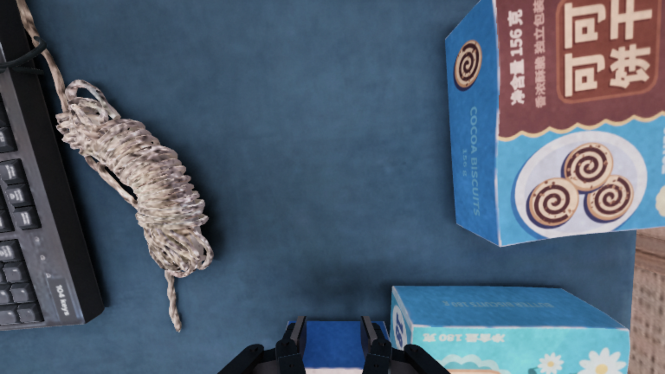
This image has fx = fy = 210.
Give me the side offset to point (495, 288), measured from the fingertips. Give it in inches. right by 6.0
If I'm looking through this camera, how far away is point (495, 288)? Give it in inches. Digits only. 7.9
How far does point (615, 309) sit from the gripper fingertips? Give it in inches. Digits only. 10.8
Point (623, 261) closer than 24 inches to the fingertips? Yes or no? yes
